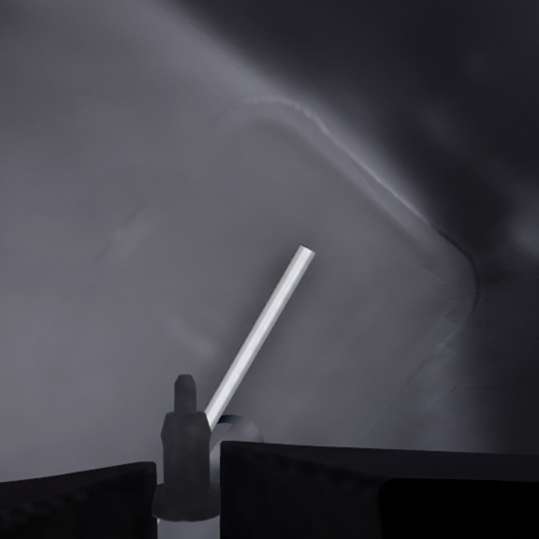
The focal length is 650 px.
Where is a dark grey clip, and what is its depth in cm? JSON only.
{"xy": [191, 428], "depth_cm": 8.1}
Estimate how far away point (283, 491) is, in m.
0.031
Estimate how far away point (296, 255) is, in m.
0.143
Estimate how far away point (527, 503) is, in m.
0.036
